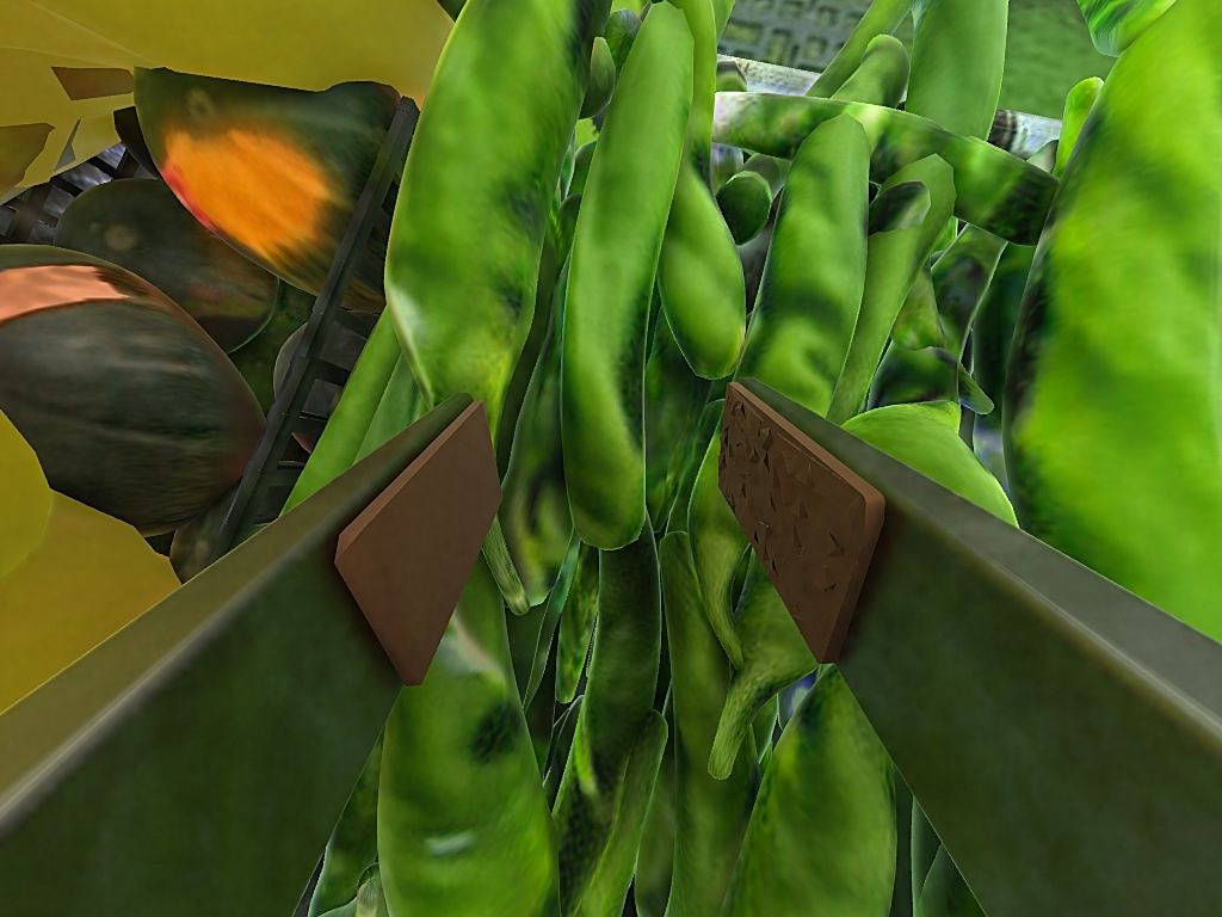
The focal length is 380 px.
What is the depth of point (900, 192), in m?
0.115
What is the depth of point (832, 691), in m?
0.088
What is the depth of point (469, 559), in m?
0.068
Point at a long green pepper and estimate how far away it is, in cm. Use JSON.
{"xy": [623, 197], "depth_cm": 9.6}
